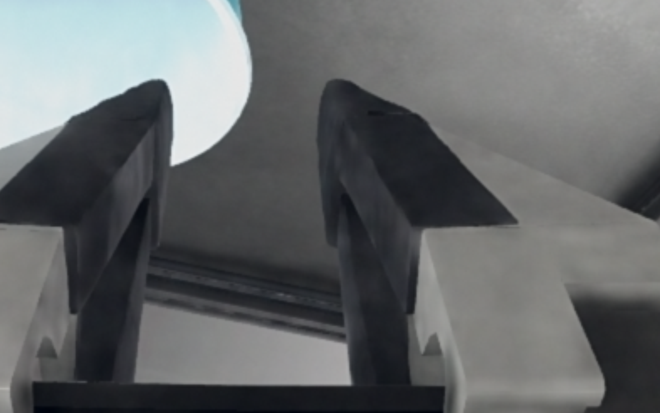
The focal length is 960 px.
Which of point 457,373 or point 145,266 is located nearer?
point 457,373

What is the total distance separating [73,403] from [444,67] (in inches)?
12.13

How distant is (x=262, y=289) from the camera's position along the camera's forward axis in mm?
529

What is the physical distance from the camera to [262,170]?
0.448 m

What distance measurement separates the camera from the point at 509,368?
0.081m

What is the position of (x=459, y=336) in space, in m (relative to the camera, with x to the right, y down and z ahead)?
(0.011, 0.011, 0.084)

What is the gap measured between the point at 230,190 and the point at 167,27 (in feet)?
0.651

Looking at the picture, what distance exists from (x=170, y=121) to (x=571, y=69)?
249mm

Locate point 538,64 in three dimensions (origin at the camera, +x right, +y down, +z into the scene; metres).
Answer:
(0.080, -0.055, 0.374)

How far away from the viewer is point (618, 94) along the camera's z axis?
0.385 m

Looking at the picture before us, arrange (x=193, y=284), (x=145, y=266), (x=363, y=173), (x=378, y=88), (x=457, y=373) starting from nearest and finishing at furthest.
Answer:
(x=457, y=373) → (x=363, y=173) → (x=145, y=266) → (x=378, y=88) → (x=193, y=284)

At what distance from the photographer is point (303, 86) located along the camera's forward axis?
0.395 metres

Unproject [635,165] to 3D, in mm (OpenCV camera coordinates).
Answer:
(131, -18, 421)

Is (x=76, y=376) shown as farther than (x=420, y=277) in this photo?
Yes

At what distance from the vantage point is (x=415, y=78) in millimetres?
386

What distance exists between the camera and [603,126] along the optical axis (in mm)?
402

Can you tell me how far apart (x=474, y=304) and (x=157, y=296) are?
0.455 metres

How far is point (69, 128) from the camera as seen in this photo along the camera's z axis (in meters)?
0.128

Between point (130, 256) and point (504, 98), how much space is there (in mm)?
278

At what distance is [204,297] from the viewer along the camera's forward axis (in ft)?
1.698

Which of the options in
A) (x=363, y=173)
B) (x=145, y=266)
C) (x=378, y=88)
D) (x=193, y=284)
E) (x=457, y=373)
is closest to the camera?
(x=457, y=373)

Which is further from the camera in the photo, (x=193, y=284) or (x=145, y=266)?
(x=193, y=284)

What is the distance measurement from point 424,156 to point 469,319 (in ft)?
0.118
